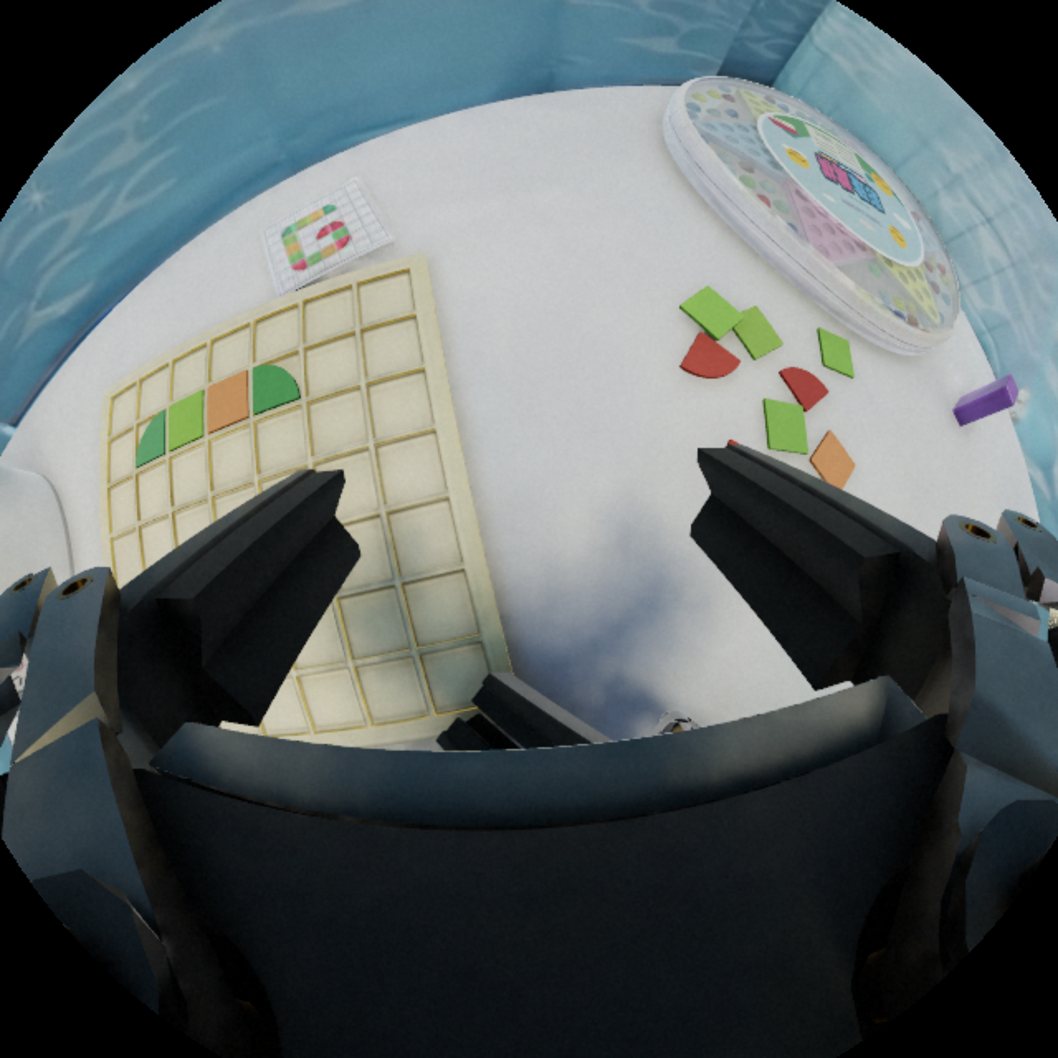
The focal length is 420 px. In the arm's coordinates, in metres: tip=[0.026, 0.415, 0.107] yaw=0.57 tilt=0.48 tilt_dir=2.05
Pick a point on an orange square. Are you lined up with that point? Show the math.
Orange square: at (222, 409)
Spot straight below the gripper: (515, 512)
Offset right in the image ~ -0.141 m
Offset up in the image ~ 0.060 m
Image right, in the arm's axes = (cos(yaw), sin(yaw)) = (cos(0.57), sin(0.57)) = (0.842, 0.540)
Image up, in the arm's axes = (-sin(yaw), cos(yaw)) = (-0.540, 0.842)
Move = offset right * image right + offset up * image up = -0.141 * (0.842, 0.540) + 0.060 * (-0.540, 0.842) = (-0.151, -0.026) m
Goal = tip + move = (0.026, 0.415) + (-0.151, -0.026) = (-0.125, 0.389) m
Length of the move = sqrt((-0.151)**2 + (-0.026)**2) = 0.153 m
Lined up (within 0.02 m)? 0.153 >= 0.02, so no
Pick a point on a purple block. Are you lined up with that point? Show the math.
Purple block: at (986, 397)
Spot straight below the gripper: (515, 512)
Offset right in the image ~ 0.338 m
Offset up in the image ~ 0.065 m
Image right, in the arm's axes = (cos(yaw), sin(yaw)) = (cos(0.57), sin(0.57)) = (0.842, 0.540)
Image up, in the arm's axes = (-sin(yaw), cos(yaw)) = (-0.540, 0.842)
Move = offset right * image right + offset up * image up = 0.338 * (0.842, 0.540) + 0.065 * (-0.540, 0.842) = (0.249, 0.237) m
Goal = tip + move = (0.026, 0.415) + (0.249, 0.237) = (0.275, 0.652) m
Length of the move = sqrt(0.249**2 + 0.237**2) = 0.344 m
Lined up (within 0.02 m)? 0.344 >= 0.02, so no
